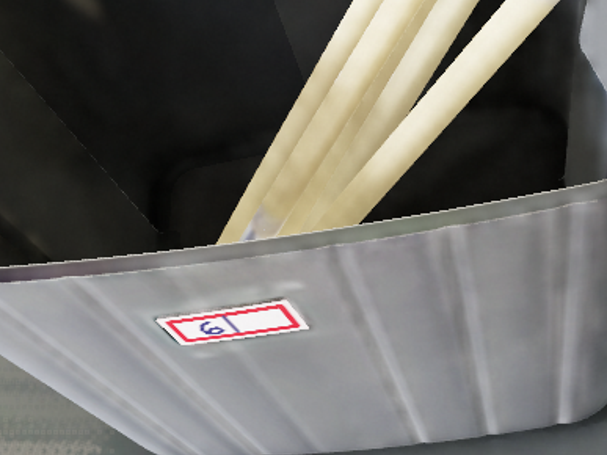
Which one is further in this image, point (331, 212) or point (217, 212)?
point (217, 212)

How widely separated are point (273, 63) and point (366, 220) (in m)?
0.054

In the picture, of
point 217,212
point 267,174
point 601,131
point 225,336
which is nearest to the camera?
point 225,336

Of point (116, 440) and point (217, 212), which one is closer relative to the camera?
point (116, 440)

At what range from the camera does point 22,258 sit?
21.8 centimetres

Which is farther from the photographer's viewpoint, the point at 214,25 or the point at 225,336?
the point at 214,25

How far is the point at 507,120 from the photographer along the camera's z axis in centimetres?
28.3

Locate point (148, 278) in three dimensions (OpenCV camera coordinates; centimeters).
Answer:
(-2.5, 0.8, 15.1)

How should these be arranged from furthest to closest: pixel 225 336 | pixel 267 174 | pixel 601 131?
pixel 267 174 > pixel 601 131 > pixel 225 336

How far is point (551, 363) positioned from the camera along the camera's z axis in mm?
195

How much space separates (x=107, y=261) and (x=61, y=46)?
0.389 feet

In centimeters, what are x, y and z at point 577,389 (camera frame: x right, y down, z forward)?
(6.3, 3.7, 21.2)

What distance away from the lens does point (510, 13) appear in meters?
0.168

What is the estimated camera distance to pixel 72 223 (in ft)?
0.777

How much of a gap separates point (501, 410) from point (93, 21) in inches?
5.82

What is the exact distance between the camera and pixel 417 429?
0.230m

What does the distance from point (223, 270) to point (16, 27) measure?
4.59 inches

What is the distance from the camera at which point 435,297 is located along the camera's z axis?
161 mm

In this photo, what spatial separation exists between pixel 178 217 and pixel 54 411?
2.75 inches

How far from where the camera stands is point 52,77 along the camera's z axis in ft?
0.807

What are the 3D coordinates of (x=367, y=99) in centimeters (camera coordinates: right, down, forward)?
(1.4, -2.9, 20.6)

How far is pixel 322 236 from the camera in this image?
0.466 feet

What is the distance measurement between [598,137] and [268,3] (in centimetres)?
9.9
